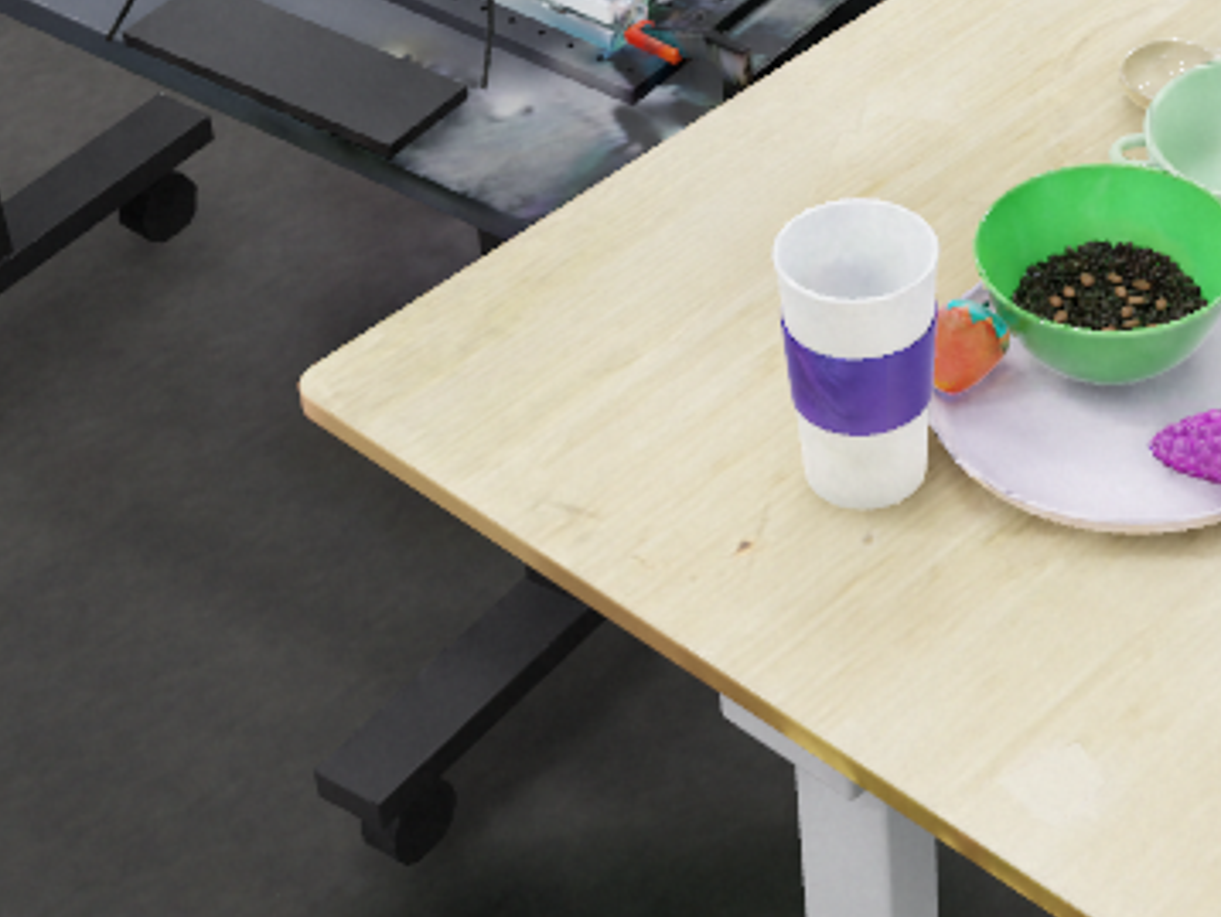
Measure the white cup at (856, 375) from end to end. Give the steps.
Real size ≈ 17.4 cm
Opposite edges: (856, 198), (856, 507)
Apparent size = 507 − 198 = 309 px
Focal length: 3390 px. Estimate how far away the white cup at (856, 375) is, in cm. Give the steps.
Depth = focal length × real size / apparent size = 3390 × 17.4 / 309 = 190.9 cm
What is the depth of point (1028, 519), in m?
1.88
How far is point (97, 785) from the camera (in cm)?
284.1
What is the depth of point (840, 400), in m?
1.83
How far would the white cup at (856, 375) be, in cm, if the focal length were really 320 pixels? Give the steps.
Depth = focal length × real size / apparent size = 320 × 17.4 / 309 = 18.0 cm
